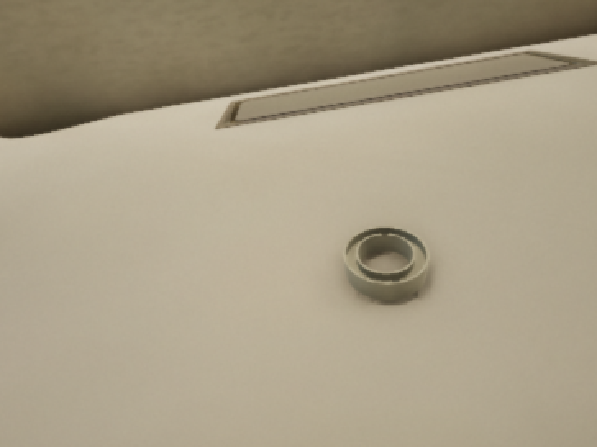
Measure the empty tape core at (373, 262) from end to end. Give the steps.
Actual size ≈ 3.8 cm
Opposite edges: (344, 262), (427, 262)
Size in the image = 427 - 344 = 83 px
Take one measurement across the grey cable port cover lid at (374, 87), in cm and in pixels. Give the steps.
Actual size ≈ 45.7 cm
Opposite edges: (237, 111), (551, 58)
Size in the image = sqrt((551 - 237)^2 + (111 - 58)^2) = 318 px
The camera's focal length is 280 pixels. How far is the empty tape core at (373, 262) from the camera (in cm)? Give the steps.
Distance from the camera = focal length * actual size / size in the image = 280 * 3.8 / 83 = 12.8 cm
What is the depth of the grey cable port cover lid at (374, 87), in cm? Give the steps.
Distance from the camera = focal length * actual size / size in the image = 280 * 45.7 / 318 = 40.2 cm
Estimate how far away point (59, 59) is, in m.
0.47
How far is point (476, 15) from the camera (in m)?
0.48
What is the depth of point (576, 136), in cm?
21.6
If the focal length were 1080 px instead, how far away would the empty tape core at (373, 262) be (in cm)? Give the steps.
Distance from the camera = focal length * actual size / size in the image = 1080 * 3.8 / 83 = 49.4 cm
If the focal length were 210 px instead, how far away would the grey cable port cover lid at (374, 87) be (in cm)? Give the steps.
Distance from the camera = focal length * actual size / size in the image = 210 * 45.7 / 318 = 30.2 cm
